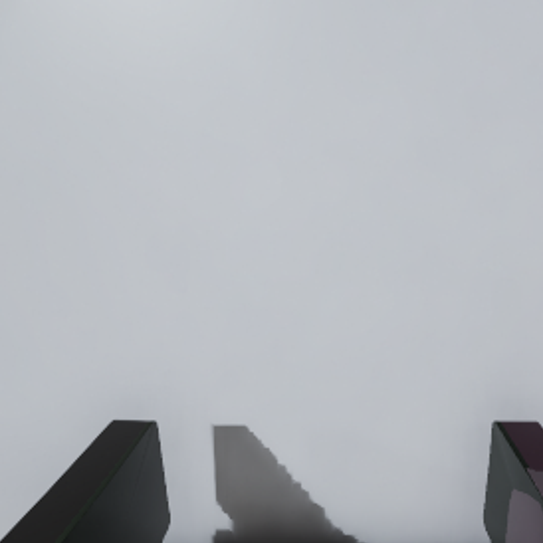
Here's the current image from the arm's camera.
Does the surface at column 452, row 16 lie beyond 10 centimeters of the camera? Nope
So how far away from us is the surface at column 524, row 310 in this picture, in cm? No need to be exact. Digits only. 8
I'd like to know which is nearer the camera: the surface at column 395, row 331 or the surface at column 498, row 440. surface at column 498, row 440
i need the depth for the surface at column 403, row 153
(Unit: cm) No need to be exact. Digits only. 8
